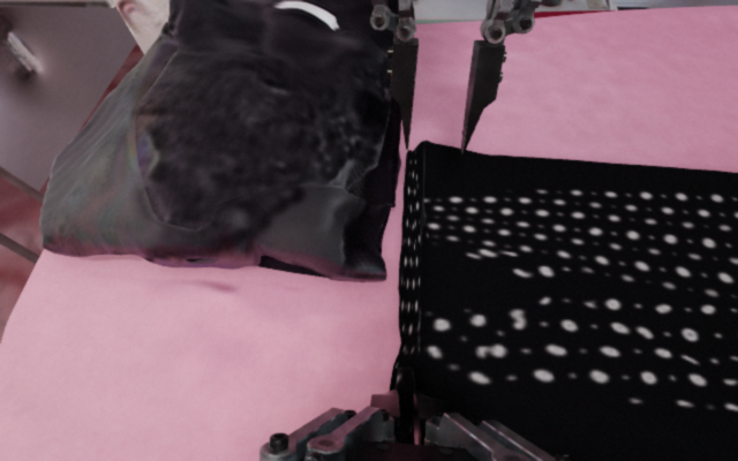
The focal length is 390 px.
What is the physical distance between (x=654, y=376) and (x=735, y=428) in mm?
41

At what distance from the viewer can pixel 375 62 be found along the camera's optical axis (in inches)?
13.22

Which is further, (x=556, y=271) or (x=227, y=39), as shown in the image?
(x=227, y=39)

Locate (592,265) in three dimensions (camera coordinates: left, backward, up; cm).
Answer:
(-14.4, -25.3, -2.3)

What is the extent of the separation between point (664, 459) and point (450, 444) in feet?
0.468

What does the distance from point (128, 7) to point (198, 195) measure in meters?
0.478

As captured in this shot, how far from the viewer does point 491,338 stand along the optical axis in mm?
232

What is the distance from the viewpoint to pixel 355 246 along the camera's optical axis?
0.260m

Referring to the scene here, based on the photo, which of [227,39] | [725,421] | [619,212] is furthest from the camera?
[227,39]

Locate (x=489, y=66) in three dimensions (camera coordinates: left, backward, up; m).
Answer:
(-0.061, -0.199, 0.083)

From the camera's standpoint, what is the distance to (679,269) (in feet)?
0.821

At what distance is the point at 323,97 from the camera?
0.988 feet

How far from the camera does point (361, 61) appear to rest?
330 millimetres

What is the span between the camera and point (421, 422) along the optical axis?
158 millimetres

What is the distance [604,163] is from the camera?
29.6 cm

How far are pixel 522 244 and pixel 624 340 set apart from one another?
79 millimetres

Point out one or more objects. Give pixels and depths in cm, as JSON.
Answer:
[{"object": "folded dark garment", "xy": [238, 235], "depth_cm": 23.4}]

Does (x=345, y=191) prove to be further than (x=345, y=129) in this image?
No
